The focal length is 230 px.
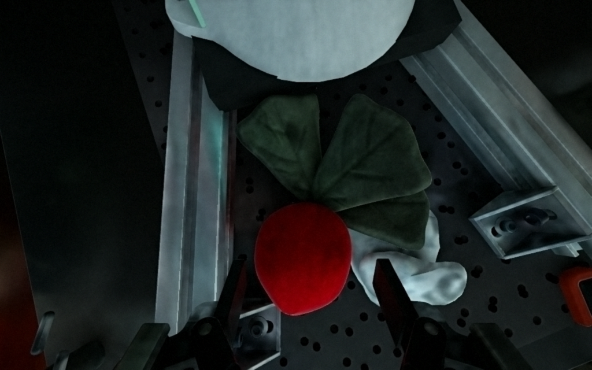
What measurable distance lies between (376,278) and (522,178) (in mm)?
153

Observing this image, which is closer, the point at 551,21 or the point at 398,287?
the point at 398,287

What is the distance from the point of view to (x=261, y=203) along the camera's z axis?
19.4 centimetres

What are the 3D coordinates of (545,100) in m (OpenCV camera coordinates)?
(0.177, -0.060, 0.163)

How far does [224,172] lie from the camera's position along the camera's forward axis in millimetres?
165

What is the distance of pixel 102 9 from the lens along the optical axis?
0.762ft

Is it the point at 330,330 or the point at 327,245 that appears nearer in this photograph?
the point at 327,245

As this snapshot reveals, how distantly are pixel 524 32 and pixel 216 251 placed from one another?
1.140 ft

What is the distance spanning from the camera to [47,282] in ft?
0.650

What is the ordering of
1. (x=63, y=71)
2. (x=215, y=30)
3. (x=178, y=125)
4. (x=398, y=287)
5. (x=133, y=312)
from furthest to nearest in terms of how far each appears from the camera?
(x=63, y=71), (x=133, y=312), (x=178, y=125), (x=215, y=30), (x=398, y=287)

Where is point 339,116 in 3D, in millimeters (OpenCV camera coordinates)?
(39, -61, 203)

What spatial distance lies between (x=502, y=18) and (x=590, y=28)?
0.087 m

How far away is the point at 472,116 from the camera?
0.620 feet

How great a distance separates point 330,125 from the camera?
0.202 metres

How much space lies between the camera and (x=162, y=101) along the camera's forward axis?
20.6 cm

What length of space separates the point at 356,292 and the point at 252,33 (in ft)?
0.630

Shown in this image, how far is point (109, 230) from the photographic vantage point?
204 mm
